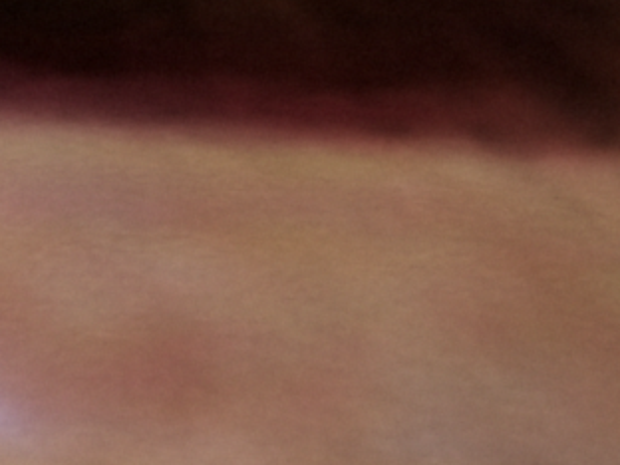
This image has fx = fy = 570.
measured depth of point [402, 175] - 0.080 m
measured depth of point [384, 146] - 0.084 m
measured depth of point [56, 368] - 0.064 m
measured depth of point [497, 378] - 0.057 m
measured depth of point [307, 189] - 0.080 m
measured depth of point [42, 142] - 0.091 m
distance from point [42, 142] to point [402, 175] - 0.053 m
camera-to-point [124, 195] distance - 0.082 m
